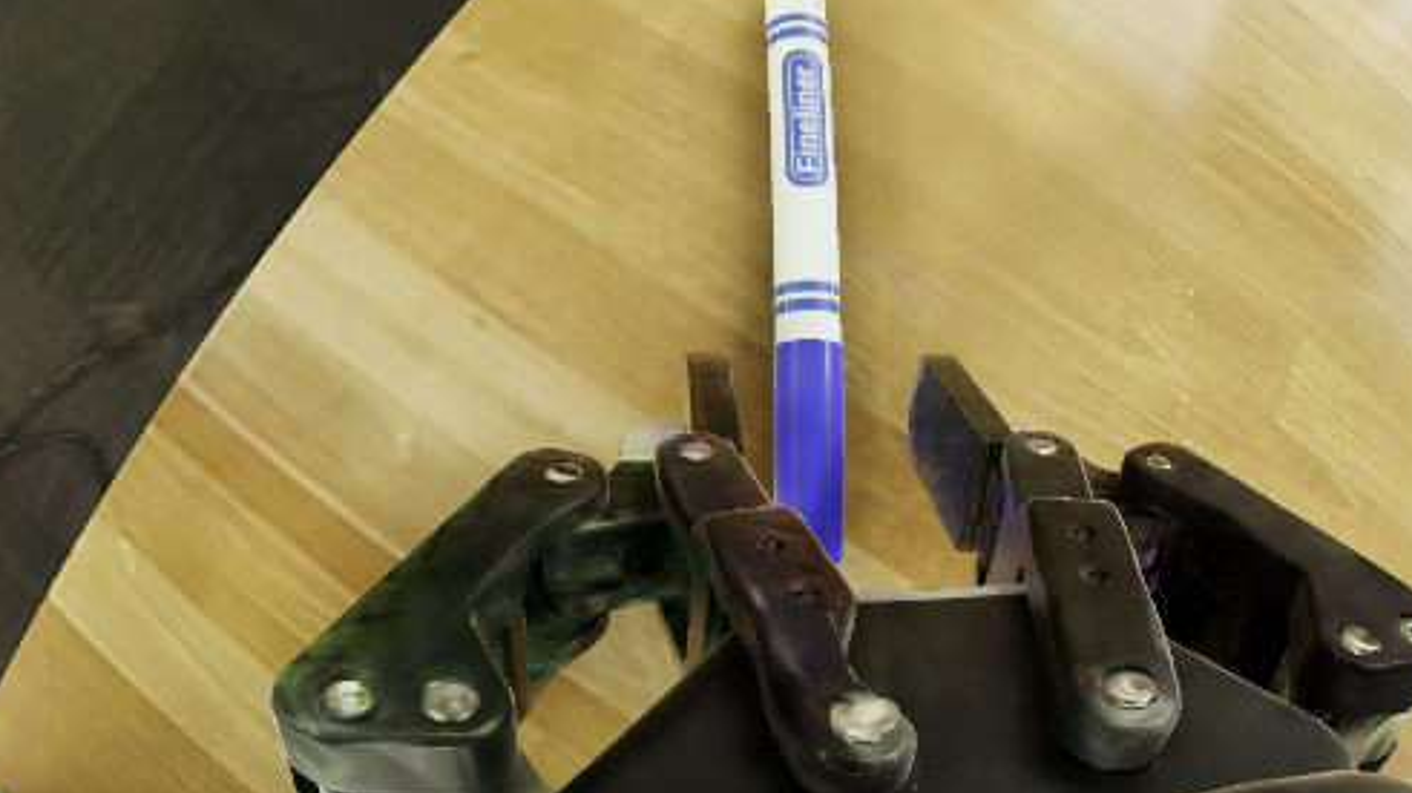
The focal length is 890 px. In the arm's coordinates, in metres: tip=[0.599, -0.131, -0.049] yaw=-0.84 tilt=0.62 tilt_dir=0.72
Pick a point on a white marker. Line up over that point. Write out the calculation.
White marker: at (792, 127)
Spot straight below the gripper: (808, 397)
Gap right in the picture ~ -0.002 m
Gap up in the picture ~ 0.059 m
Picture right, in the arm's axes = (cos(yaw), sin(yaw)) = (cos(-0.84), sin(-0.84)) = (0.667, -0.745)
Picture up, in the arm's axes = (-sin(yaw), cos(yaw)) = (0.745, 0.667)
Move = gap right * picture right + gap up * picture up = -0.002 * (0.667, -0.745) + 0.059 * (0.745, 0.667) = (0.043, 0.041) m
Goal = tip + move = (0.599, -0.131) + (0.043, 0.041) = (0.642, -0.090) m
Distance to move = sqrt(0.043**2 + 0.041**2) = 0.059 m
Lined up before the move (within 0.02 m)? 0.059 >= 0.02, so no
